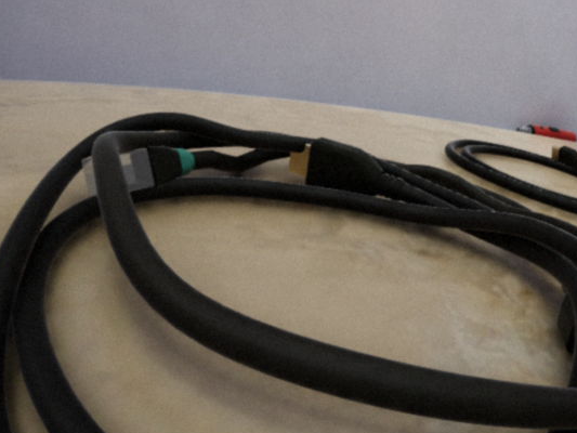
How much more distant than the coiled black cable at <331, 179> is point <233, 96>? around 21 centimetres
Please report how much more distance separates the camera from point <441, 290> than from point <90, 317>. around 3 centimetres
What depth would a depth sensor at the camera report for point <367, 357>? around 5 centimetres
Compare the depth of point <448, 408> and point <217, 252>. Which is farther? point <217, 252>
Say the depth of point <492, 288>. around 11 centimetres
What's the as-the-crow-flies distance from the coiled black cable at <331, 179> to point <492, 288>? around 7 centimetres
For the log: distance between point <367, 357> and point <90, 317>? around 5 centimetres
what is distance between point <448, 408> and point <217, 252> around 7 centimetres
